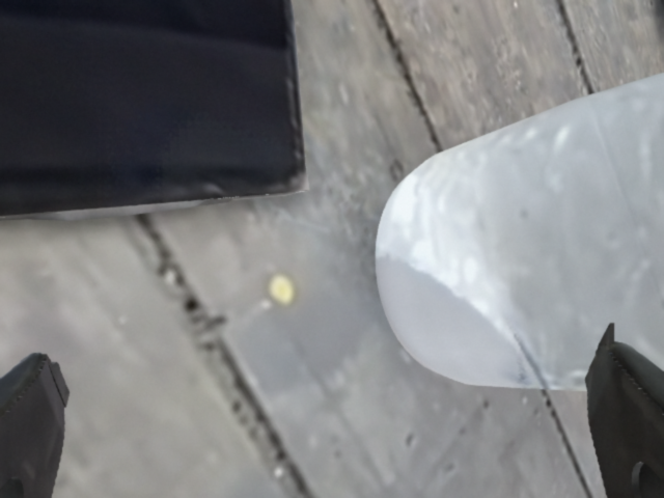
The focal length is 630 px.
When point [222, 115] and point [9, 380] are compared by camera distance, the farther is point [222, 115].
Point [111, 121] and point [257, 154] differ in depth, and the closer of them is point [111, 121].
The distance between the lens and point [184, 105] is 19 cm.
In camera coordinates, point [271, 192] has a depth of 22 cm.
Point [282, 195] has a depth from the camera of 22 cm.
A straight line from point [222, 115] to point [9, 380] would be 12 cm long.
